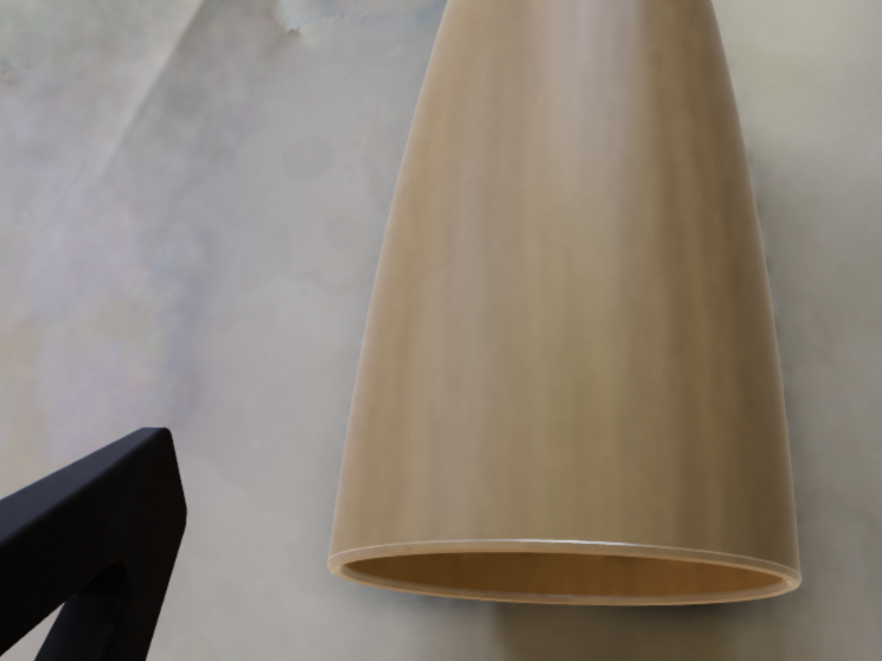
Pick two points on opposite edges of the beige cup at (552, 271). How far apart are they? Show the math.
Physical size ≈ 6.0 cm
Opposite edges: (376, 271), (767, 271)
Apparent size = 767 − 376 = 391 px
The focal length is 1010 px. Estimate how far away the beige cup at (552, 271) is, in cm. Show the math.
Depth = focal length × physical size / apparent size = 1010 × 6.0 / 391 = 15.5 cm
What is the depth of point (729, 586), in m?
0.169
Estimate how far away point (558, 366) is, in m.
0.131
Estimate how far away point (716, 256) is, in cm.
14.7
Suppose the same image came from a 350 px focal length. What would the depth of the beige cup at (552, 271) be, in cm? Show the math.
Depth = focal length × physical size / apparent size = 350 × 6.0 / 391 = 5.4 cm
